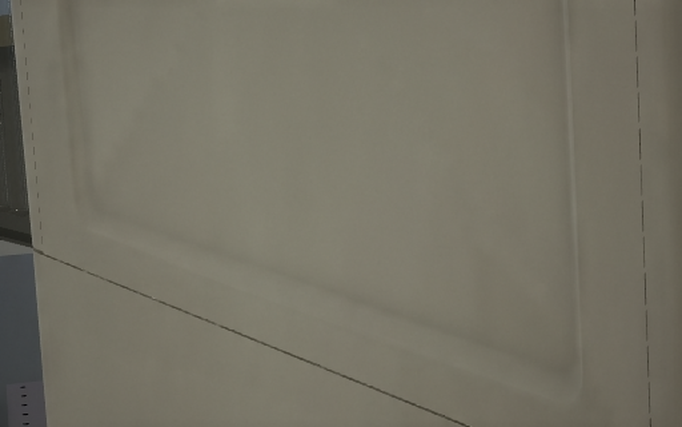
What's the distance to point 458,338 from the camera position? Reply in plain English.
Answer: Approximately 468 millimeters.
What's the distance to point 319,258 from the camera position? Reply in plain English.
Answer: Approximately 513 millimeters.
What's the distance to point 601,328 from the camera position? Reply in plain English.
Answer: Approximately 422 millimeters.
What's the distance to point 81,371 from the camera position? Reply in plain English.
Answer: Approximately 628 millimeters.
What's the distance to point 155,244 from the camera position? Reply in plain English.
Answer: Approximately 581 millimeters.
What's the distance to point 581,259 from the camera position? Reply in plain English.
Answer: Approximately 424 millimeters.
